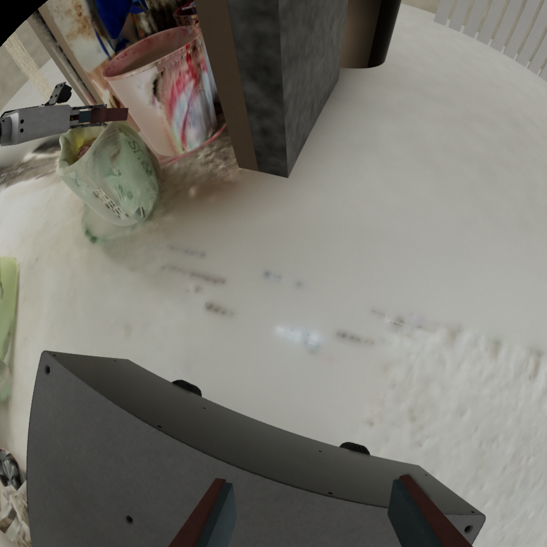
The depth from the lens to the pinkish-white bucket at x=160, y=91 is 573 millimeters.
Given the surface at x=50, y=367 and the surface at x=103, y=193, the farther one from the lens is the surface at x=103, y=193.
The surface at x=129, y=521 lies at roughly 177 millimeters from the camera.
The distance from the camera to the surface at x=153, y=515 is 178 millimeters.
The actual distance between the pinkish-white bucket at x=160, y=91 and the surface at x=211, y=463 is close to 792 millimeters.
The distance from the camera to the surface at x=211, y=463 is 196 millimeters.
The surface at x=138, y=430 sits 210 millimeters from the camera.
